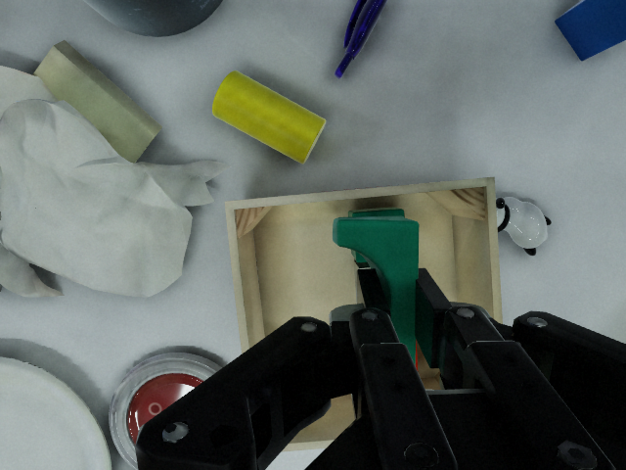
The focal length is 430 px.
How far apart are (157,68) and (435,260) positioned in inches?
8.28

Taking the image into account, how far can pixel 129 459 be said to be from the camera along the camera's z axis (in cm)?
28.1

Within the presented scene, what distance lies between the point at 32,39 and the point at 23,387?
218mm

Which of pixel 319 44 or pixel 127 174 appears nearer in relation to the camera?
pixel 127 174

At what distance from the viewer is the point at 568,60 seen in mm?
259

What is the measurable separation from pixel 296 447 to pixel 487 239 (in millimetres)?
145

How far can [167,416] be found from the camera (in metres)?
0.086

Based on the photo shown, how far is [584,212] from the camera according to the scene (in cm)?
26.9

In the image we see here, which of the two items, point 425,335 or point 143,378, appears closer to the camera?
point 425,335

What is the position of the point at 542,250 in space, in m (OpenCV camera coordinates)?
(0.146, 0.010, 0.272)

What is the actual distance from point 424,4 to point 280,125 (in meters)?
0.117

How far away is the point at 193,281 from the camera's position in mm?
276

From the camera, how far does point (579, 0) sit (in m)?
0.256

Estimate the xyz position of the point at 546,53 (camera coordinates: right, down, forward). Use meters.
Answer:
(0.142, -0.110, 0.259)

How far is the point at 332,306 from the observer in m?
0.274

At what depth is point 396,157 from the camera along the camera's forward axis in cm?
26.6

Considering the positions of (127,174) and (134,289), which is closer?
(127,174)
